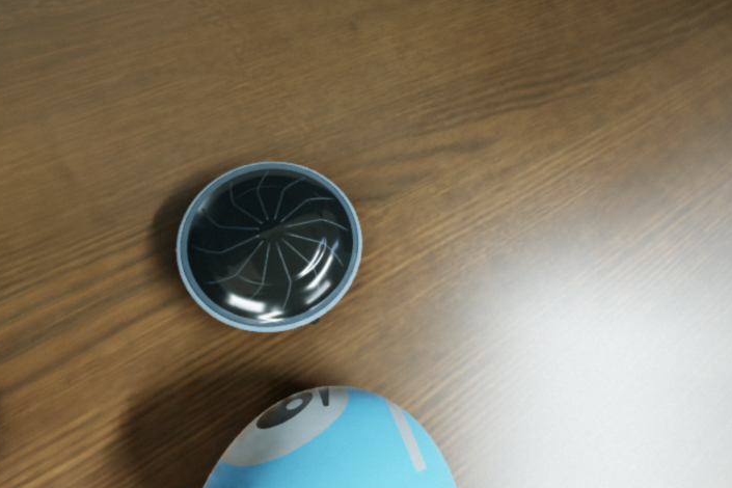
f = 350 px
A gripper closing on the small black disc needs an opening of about 0.052 m.
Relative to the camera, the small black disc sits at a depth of 0.093 m.
